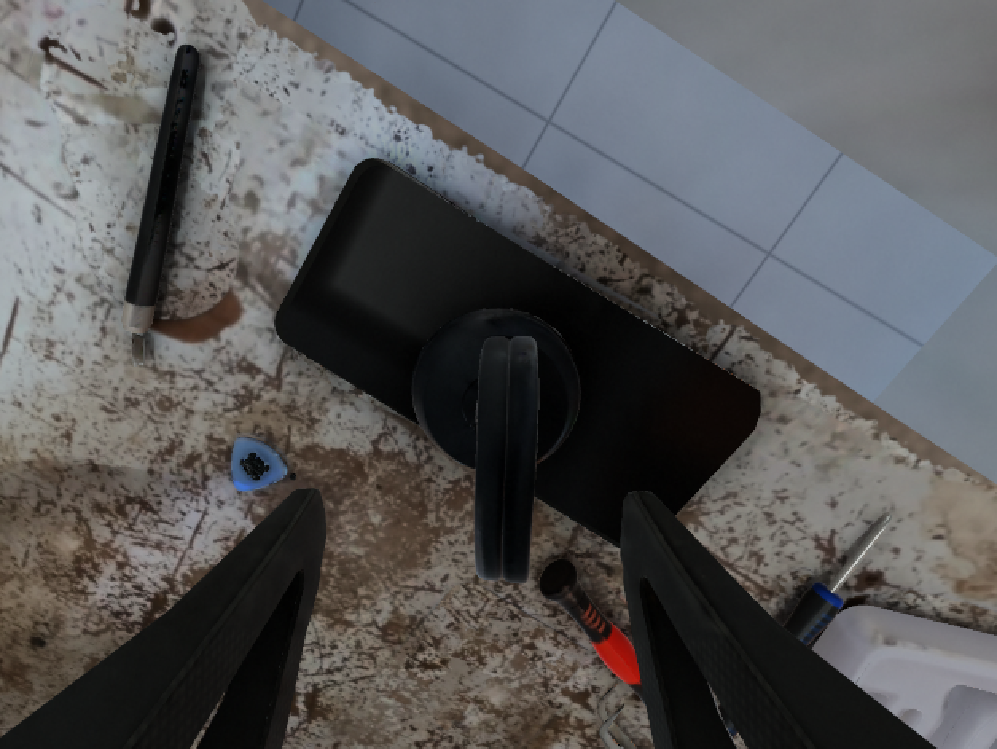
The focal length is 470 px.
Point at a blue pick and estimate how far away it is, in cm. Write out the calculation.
Location: (266, 453)
Endpoints: (231, 463), (285, 463)
Size in pixels = 285 - 231 = 54 px
Actual size ≈ 2.2 cm
Depth = focal length * actual size / size in pixels = 470 * 2.2 / 54 = 19.1 cm
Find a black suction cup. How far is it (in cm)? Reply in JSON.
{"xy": [489, 418], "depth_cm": 9.7}
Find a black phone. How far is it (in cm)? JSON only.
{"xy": [386, 292], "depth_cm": 15.5}
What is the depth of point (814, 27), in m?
0.564
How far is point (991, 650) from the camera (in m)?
0.171
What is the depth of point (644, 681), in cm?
8.6
